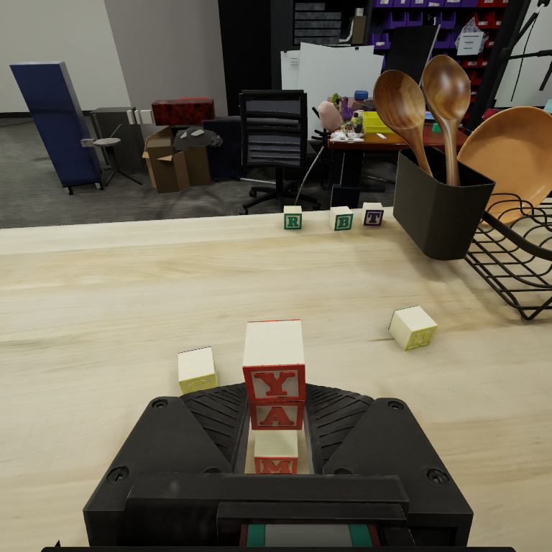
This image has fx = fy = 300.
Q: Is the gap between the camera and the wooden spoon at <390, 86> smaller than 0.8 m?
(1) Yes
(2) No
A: 1
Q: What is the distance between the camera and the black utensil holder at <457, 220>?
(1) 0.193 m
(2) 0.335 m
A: 2
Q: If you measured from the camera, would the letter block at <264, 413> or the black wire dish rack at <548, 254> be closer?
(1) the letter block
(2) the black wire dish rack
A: 1
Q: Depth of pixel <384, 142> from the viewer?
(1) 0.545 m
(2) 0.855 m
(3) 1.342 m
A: 3
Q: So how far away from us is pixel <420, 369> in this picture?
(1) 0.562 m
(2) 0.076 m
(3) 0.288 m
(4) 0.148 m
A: 3
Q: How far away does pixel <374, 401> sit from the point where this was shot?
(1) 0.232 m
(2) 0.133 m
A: 2
